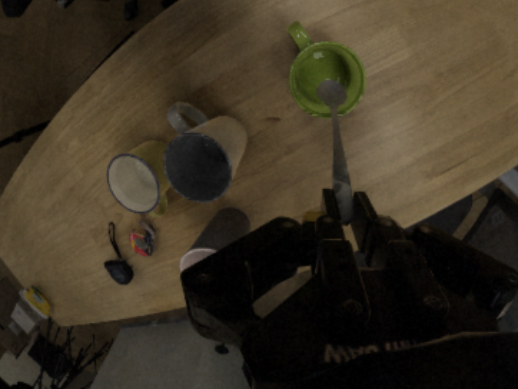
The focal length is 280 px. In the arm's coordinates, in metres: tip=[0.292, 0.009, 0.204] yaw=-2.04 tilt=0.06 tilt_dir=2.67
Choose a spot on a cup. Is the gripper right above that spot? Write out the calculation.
Cup: pixel (199, 163)
Where the gripper would land: (319, 119)
Offset right in the image ~ -0.162 m
Offset up in the image ~ -0.062 m
Image right, in the arm's axes = (cos(yaw), sin(yaw)) = (cos(-2.04), sin(-2.04)) = (-0.452, -0.892)
Image up, in the arm's axes = (-sin(yaw), cos(yaw)) = (0.892, -0.452)
Move = offset right * image right + offset up * image up = -0.162 * (-0.452, -0.892) + (-0.062) * (0.892, -0.452) = (0.018, 0.173) m
Goal = tip + move = (0.292, 0.009) + (0.018, 0.173) = (0.310, 0.182) m
Distance to move = sqrt(0.018**2 + 0.173**2) = 0.174 m
Lined up (within 0.02 m)? 0.174 >= 0.02, so no
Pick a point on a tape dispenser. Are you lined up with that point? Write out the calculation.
Tape dispenser: pixel (150, 230)
Where the gripper would land: (319, 119)
Offset right in the image ~ -0.289 m
Offset up in the image ~ -0.224 m
Image right, in the arm's axes = (cos(yaw), sin(yaw)) = (cos(-2.04), sin(-2.04)) = (-0.452, -0.892)
Image up, in the arm's axes = (-sin(yaw), cos(yaw)) = (0.892, -0.452)
Move = offset right * image right + offset up * image up = -0.289 * (-0.452, -0.892) + (-0.224) * (0.892, -0.452) = (-0.069, 0.359) m
Goal = tip + move = (0.292, 0.009) + (-0.069, 0.359) = (0.223, 0.368) m
Distance to move = sqrt((-0.069)**2 + 0.359**2) = 0.366 m
Lined up (within 0.02 m)? 0.366 >= 0.02, so no
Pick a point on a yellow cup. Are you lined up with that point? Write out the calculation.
Yellow cup: pixel (148, 188)
Where the gripper would land: (319, 119)
Offset right in the image ~ -0.274 m
Offset up in the image ~ -0.129 m
Image right, in the arm's axes = (cos(yaw), sin(yaw)) = (cos(-2.04), sin(-2.04)) = (-0.452, -0.892)
Image up, in the arm's axes = (-sin(yaw), cos(yaw)) = (0.892, -0.452)
Move = offset right * image right + offset up * image up = -0.274 * (-0.452, -0.892) + (-0.129) * (0.892, -0.452) = (0.009, 0.303) m
Goal = tip + move = (0.292, 0.009) + (0.009, 0.303) = (0.301, 0.312) m
Distance to move = sqrt(0.009**2 + 0.303**2) = 0.303 m
Lined up (within 0.02 m)? 0.303 >= 0.02, so no
